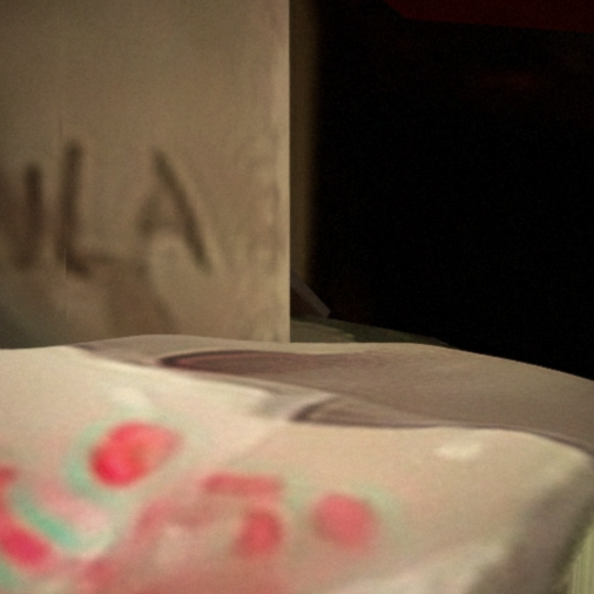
Comparing how far the surface at (397, 345) and the surface at (119, 373) are from the camera, the nearer is the surface at (119, 373).
In the real scene, the surface at (119, 373) and the surface at (397, 345) are separated by 11.7 cm, point to point.
Measured from the camera, the surface at (126, 167) is 46.9 cm away.
In this image, the depth of the surface at (92, 348) is roughly 36.1 cm.
In camera coordinates, the surface at (144, 139) has a depth of 47.0 cm.
The straight-line distance between the surface at (144, 139) and the surface at (92, 348) is 12.0 cm.
The surface at (236, 257) appears at a camera distance of 49.4 cm.
